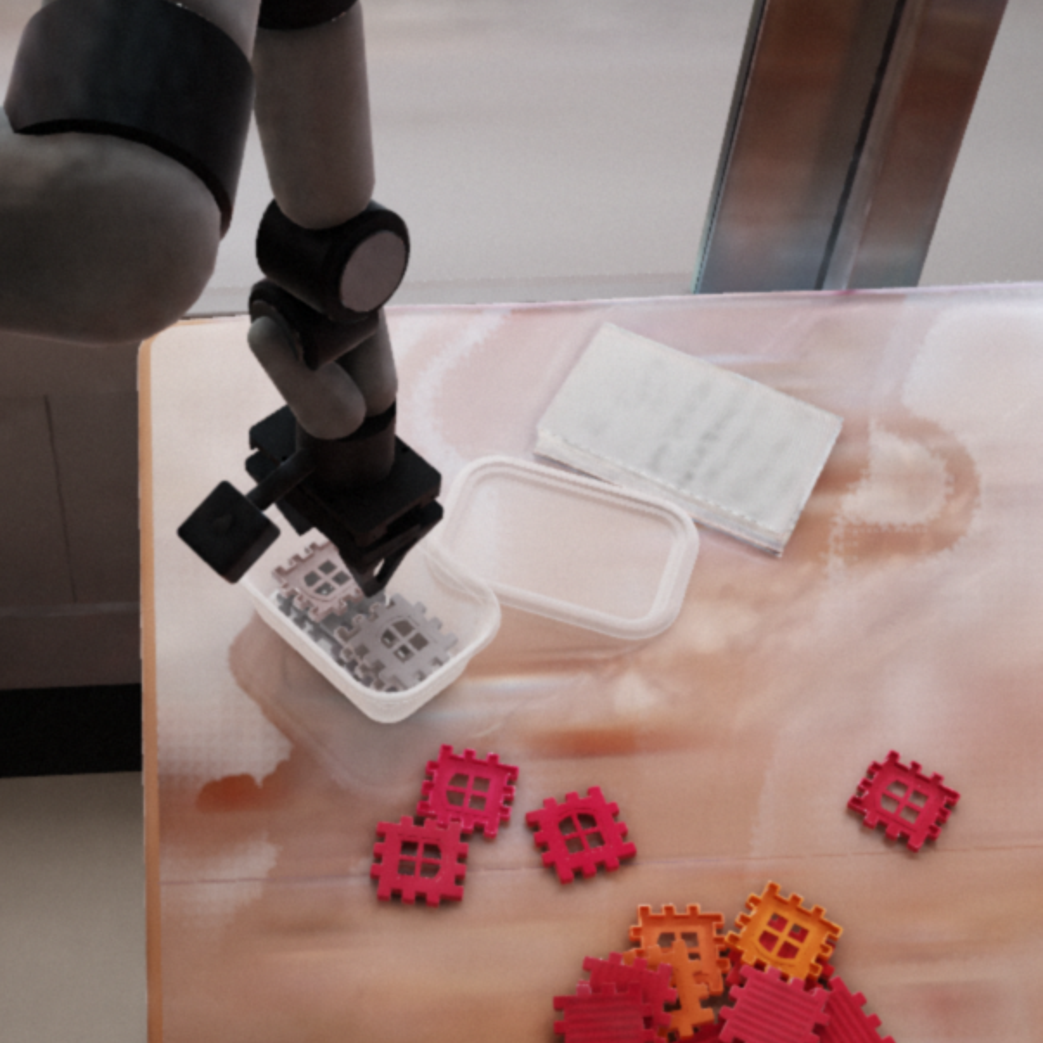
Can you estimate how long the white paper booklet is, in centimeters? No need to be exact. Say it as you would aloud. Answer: eighteen centimetres
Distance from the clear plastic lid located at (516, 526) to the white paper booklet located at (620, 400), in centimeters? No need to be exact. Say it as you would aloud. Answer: twelve centimetres
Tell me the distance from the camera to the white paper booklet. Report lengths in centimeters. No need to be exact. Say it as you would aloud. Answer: one hundred forty-six centimetres
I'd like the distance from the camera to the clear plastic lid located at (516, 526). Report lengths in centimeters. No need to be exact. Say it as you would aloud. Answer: one hundred forty-one centimetres
